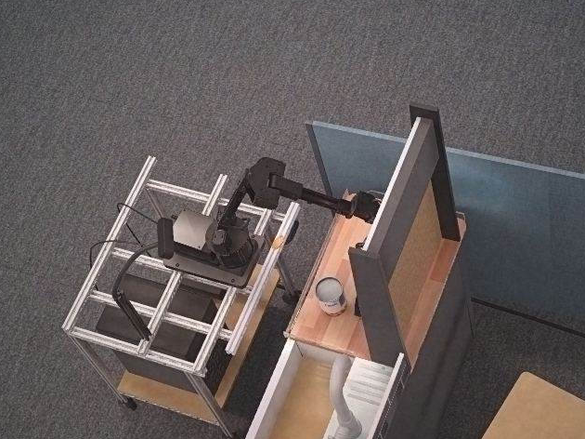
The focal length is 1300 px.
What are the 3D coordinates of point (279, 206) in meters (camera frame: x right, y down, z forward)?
(-0.038, -0.035, 3.685)

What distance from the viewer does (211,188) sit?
376.2cm

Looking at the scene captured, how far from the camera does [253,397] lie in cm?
340.8

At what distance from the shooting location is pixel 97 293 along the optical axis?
306.4cm

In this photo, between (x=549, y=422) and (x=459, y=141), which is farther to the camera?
(x=459, y=141)

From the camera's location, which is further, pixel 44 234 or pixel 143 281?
pixel 44 234

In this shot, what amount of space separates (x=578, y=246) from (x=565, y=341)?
0.373 meters

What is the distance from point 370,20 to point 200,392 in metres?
1.429

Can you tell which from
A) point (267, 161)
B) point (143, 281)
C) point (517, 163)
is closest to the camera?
point (267, 161)

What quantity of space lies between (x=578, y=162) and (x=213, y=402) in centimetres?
123.0

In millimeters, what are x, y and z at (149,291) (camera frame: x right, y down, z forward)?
(-343, 172, 3116)

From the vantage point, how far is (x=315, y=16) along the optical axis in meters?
4.004

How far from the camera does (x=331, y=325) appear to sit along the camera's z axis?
2.881 m

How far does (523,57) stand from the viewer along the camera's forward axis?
3.779 metres

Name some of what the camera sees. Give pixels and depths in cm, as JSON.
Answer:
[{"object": "tap spout", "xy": [339, 372], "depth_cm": 257.8}, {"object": "soup can", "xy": [343, 306], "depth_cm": 286.9}]

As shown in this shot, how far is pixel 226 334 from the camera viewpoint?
2.951 meters

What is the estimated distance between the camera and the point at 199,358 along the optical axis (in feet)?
9.524

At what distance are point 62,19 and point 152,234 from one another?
905 millimetres
